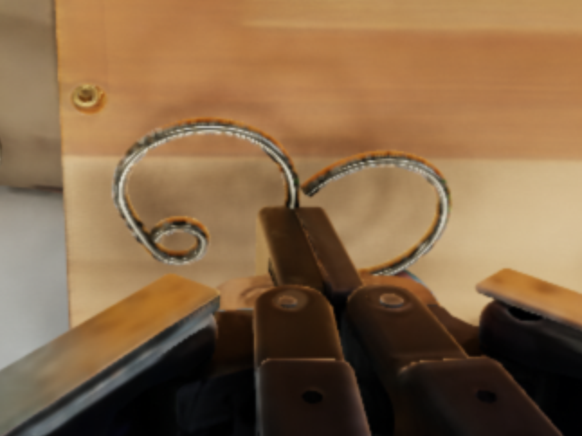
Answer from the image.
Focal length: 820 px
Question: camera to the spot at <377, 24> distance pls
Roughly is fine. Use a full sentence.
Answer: The spot at <377, 24> has a depth from the camera of 16 cm.

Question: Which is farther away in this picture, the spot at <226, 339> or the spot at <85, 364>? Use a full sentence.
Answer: Seen from the camera, of the spot at <226, 339> and the spot at <85, 364> the further one is the spot at <226, 339>.

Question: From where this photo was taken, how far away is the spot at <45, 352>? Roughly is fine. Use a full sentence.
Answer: In this image, the depth of the spot at <45, 352> is roughly 10 cm.

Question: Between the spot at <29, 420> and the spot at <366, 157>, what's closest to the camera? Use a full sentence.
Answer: Of the spot at <29, 420> and the spot at <366, 157>, the camera is closer to the spot at <29, 420>.

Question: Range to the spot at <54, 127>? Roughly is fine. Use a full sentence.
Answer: The spot at <54, 127> sits 28 cm from the camera.

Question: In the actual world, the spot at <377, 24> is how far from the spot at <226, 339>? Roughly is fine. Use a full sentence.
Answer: In the real scene, the spot at <377, 24> and the spot at <226, 339> are separated by 7 cm, point to point.

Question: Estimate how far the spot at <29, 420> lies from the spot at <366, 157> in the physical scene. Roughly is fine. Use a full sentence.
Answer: distance from the spot at <366, 157> to the spot at <29, 420> is roughly 9 cm

